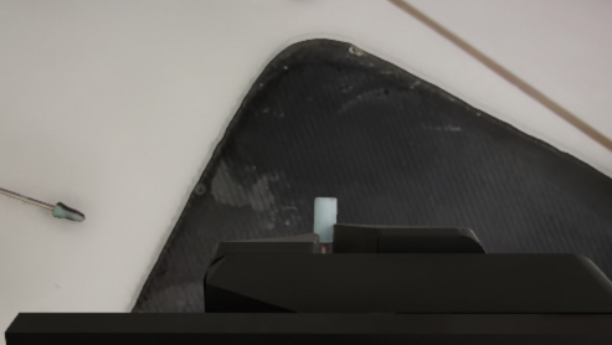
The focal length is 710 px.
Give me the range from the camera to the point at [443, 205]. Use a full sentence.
From the lens, the point at [443, 205] is about 30.8 cm away.

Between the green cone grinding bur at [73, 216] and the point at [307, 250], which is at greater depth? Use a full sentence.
Seen from the camera, of the green cone grinding bur at [73, 216] and the point at [307, 250] the further one is the green cone grinding bur at [73, 216].

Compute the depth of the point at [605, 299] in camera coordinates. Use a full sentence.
The distance between the lens and the point at [605, 299] is 11.3 cm.

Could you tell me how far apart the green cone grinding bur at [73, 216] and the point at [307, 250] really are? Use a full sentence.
The 3D distance between the green cone grinding bur at [73, 216] and the point at [307, 250] comes to 19.5 cm.

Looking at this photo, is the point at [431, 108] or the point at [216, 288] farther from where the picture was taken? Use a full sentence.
Between the point at [431, 108] and the point at [216, 288], the one lying at greater depth is the point at [431, 108].

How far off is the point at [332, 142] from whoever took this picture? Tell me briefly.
The point at [332, 142] is at a depth of 30.7 cm.

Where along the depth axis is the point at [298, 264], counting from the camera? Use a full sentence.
The estimated depth of the point at [298, 264] from the camera is 12.6 cm.

